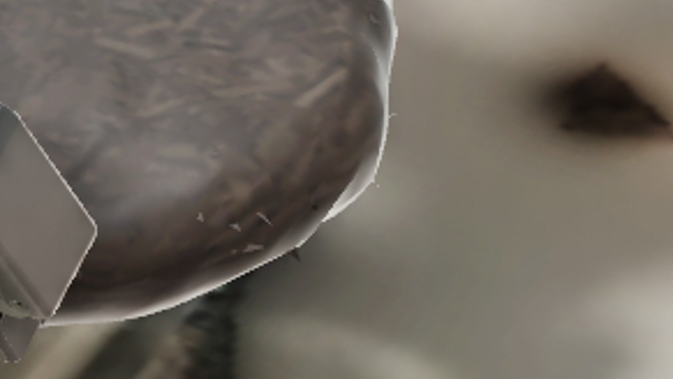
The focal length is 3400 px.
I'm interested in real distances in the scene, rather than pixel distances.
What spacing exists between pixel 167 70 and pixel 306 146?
0.04 meters

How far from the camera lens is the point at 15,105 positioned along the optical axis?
2.990 ft

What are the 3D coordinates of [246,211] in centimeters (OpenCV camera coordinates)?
(-2.4, 0.6, 89.5)

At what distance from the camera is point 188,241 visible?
0.89 m

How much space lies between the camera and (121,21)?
3.070ft

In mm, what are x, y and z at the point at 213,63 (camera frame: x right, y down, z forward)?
(-33, -34, 924)

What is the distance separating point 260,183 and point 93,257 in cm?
5.0

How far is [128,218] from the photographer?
883 millimetres

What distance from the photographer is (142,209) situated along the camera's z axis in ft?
2.90

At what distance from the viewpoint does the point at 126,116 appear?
0.91 meters

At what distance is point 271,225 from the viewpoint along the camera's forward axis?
0.90 metres

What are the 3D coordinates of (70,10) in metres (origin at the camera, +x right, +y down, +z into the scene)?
(-0.073, -0.049, 0.940)

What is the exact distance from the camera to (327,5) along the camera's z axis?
3.107 feet

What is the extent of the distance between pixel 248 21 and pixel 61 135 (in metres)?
0.07

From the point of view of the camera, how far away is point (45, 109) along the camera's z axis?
910 millimetres

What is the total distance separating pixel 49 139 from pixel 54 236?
8.2cm

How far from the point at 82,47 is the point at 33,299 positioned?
0.404 feet

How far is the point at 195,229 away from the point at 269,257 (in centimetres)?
2.8
